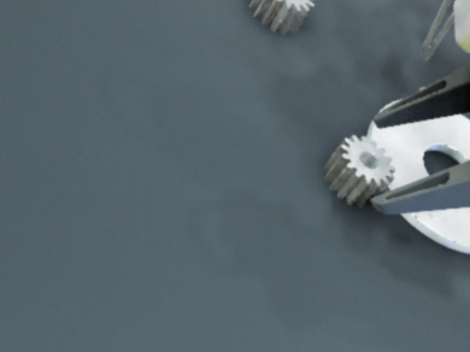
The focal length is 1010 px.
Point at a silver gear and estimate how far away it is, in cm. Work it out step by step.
Location: (362, 181)
Edge pixels: (337, 196), (378, 148)
Size in the image = sqrt((378 - 337)^2 + (196 - 148)^2) = 63 px
True size ≈ 4.4 cm
Depth = focal length * true size / size in the image = 1010 * 4.4 / 63 = 70.5 cm
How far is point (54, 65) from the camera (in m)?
0.61
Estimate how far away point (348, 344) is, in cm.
60.9
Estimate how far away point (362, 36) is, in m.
0.79
